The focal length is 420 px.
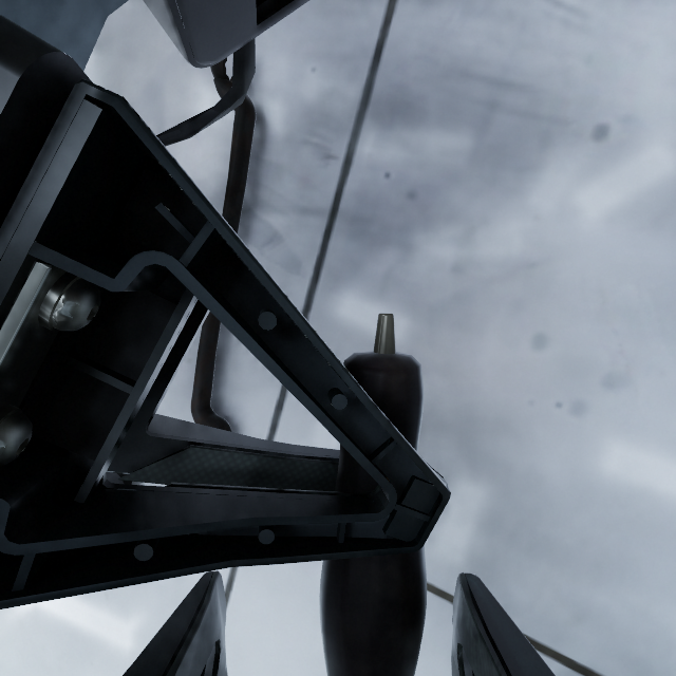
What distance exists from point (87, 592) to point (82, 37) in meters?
0.103

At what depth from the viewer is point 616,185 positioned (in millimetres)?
174

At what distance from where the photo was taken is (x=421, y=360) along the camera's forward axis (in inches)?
8.27

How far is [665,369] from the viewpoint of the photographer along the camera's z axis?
17.4 centimetres

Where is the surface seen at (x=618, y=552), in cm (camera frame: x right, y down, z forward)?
(12.4, 9.5, 18.6)

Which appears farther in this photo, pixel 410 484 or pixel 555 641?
pixel 555 641

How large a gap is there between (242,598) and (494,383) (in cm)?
20.6

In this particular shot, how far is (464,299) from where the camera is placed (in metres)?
0.200

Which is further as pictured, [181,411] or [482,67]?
[181,411]

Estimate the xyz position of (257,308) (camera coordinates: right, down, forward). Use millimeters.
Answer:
(-13, -5, 69)

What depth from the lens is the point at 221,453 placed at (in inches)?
3.64

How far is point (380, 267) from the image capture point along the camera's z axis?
0.700 feet

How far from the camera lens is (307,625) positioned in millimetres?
248

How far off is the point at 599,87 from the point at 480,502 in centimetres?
19.0

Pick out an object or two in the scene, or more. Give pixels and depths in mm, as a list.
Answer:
- black ring wrench (242, 167): 220 mm

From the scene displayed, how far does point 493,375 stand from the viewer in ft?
0.651

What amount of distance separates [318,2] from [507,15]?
0.093 m

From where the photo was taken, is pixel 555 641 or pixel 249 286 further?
pixel 555 641
